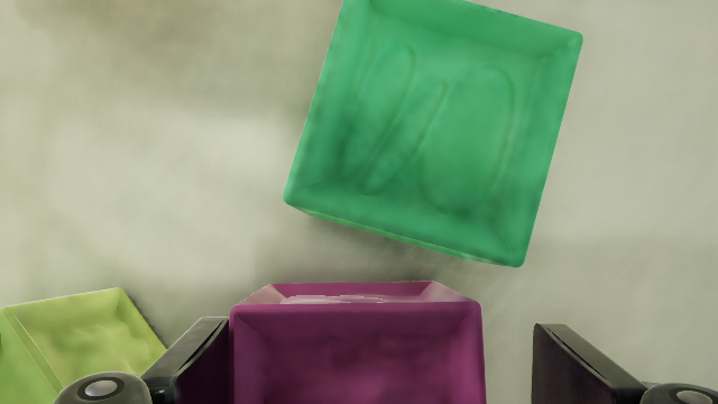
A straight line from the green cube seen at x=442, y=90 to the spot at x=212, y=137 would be 3.3 in long.
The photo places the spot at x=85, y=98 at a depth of 6.6 in.
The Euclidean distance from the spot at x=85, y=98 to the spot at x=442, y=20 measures 4.7 in.
